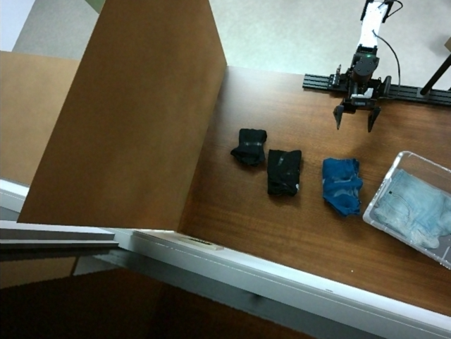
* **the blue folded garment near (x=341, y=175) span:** 21.6 centimetres
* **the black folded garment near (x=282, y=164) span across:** 12.8 centimetres
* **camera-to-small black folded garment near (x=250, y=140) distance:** 118.0 centimetres
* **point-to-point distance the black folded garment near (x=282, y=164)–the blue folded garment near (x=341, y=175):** 22.4 centimetres
